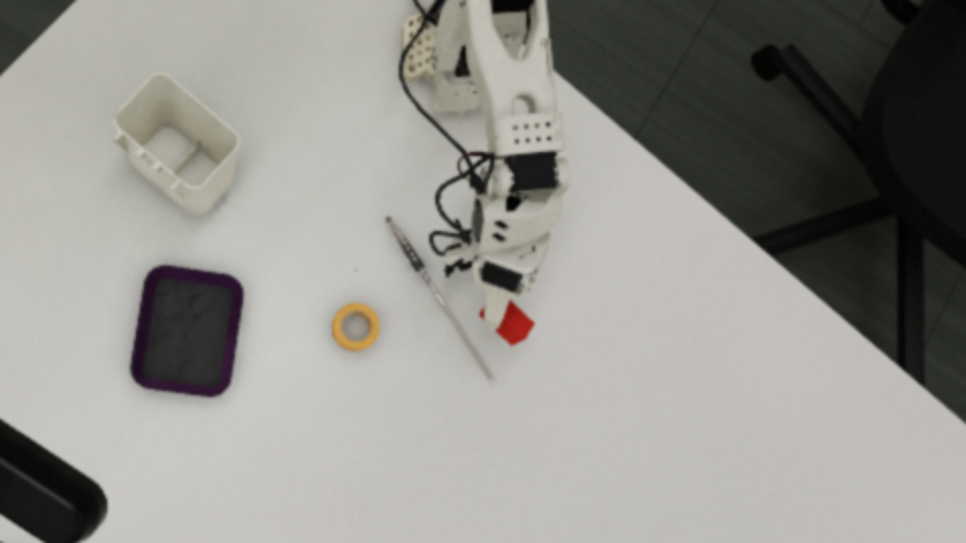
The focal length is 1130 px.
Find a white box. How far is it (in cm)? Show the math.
Location: (207, 150)
Edge pixels: (127, 101), (228, 186)
Span in the image = √((228 − 127)² + (186 − 101)²) = 132 px
Physical span ≈ 11.7 cm
Depth = focal length × physical span / span in the image = 1130 × 11.7 / 132 = 100.2 cm
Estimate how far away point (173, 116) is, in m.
0.993
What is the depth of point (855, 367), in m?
1.093
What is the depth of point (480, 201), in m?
0.848
